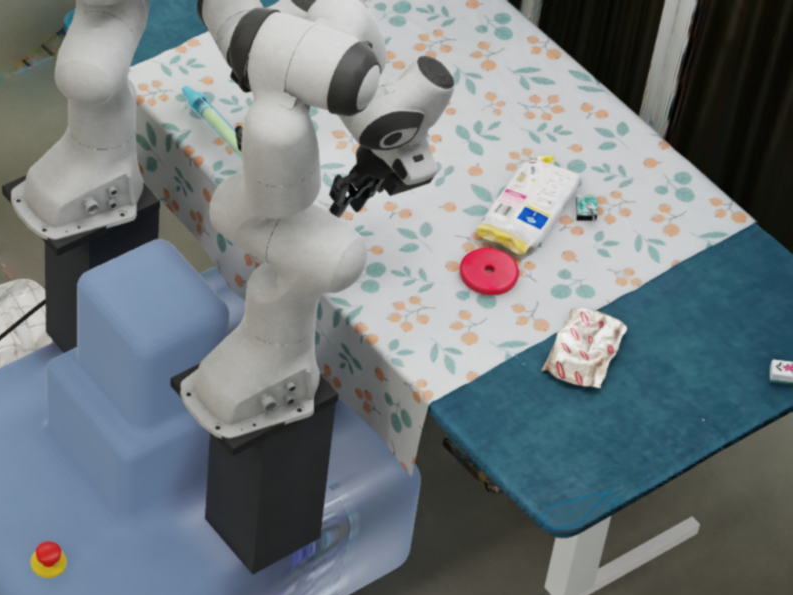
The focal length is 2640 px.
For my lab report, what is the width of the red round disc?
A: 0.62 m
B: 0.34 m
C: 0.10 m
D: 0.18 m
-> C
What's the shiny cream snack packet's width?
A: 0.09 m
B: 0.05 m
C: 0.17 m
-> A
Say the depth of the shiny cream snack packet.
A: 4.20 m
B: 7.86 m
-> A
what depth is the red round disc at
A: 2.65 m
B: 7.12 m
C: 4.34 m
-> C
